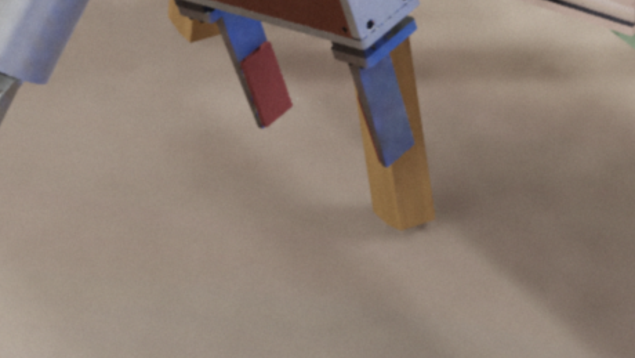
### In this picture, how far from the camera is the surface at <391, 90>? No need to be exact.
1.5 m

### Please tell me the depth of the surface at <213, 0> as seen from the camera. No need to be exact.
1.6 m

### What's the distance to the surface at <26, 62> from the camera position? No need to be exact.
1.4 m

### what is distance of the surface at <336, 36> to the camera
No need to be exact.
1.5 m

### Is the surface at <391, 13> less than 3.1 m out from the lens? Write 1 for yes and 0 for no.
1

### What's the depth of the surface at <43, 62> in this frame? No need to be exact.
1.4 m

